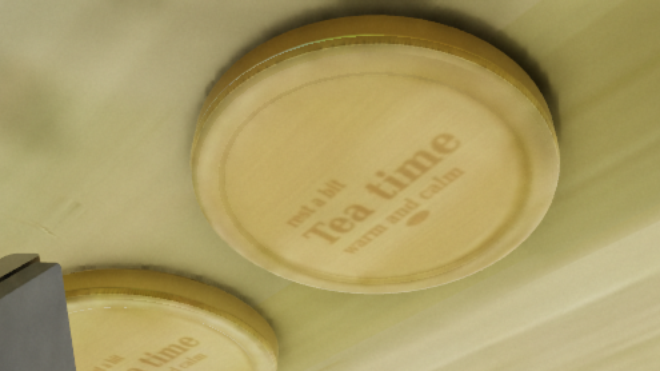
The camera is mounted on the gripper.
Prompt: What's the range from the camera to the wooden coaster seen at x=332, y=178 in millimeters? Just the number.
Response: 140

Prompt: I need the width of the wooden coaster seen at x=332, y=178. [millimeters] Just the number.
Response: 72

